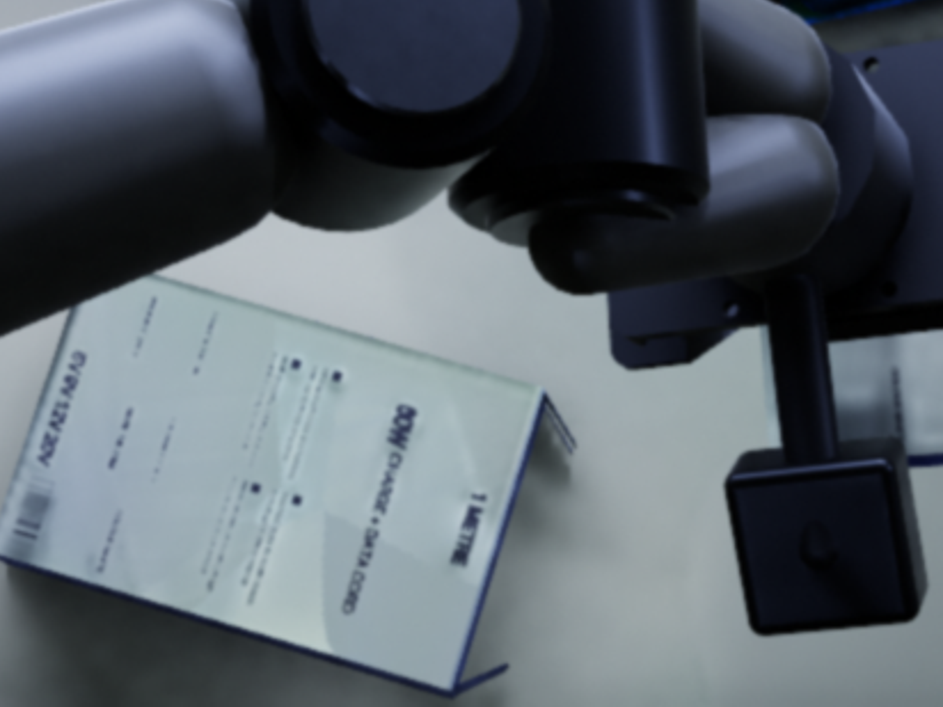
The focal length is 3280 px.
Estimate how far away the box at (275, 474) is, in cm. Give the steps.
Actual size ~ 15.3 cm
Endpoints: (36, 403), (503, 543)
Apparent size = sqrt((503 - 36)**2 + (543 - 403)**2) = 488 px
Depth = focal length * actual size / apparent size = 3280 * 15.3 / 488 = 102.8 cm
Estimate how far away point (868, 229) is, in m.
0.776
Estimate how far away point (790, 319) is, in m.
0.778
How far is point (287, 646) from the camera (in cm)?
103.0
